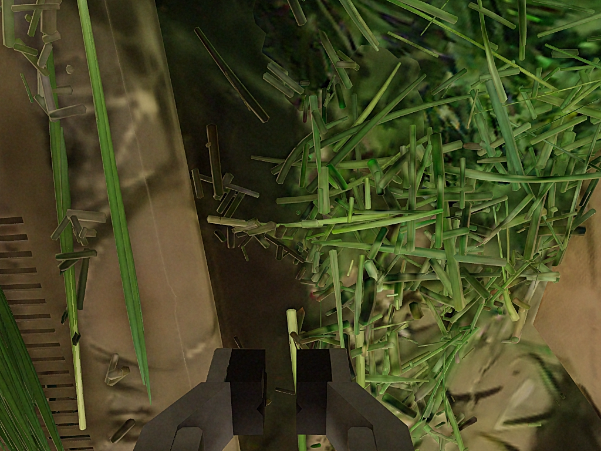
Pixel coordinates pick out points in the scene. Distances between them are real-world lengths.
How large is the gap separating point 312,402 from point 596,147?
28.7 cm

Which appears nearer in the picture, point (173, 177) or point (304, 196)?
point (173, 177)

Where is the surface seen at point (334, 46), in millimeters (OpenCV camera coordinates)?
(20, -107, 289)

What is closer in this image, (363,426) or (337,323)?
(363,426)

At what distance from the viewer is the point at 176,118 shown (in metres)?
0.279

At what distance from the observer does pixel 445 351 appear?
356mm

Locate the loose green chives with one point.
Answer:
(485, 127)

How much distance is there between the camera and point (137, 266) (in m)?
0.295

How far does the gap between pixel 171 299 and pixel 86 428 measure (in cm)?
12.4

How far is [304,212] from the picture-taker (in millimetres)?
323

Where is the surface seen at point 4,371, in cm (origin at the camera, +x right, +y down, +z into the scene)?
(-17.8, 8.8, 29.3)

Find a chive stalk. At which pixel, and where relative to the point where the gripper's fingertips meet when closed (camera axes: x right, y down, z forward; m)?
(109, 164), offset (-0.101, -0.076, 0.126)

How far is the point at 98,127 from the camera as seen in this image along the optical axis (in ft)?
0.874

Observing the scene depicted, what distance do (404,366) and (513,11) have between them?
0.807 ft

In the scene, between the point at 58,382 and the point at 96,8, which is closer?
the point at 96,8

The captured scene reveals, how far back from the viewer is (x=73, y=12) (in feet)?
0.820

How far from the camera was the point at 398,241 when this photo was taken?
0.316 m

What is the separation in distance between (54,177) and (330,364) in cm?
21.4

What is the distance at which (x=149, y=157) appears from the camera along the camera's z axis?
27.4 centimetres
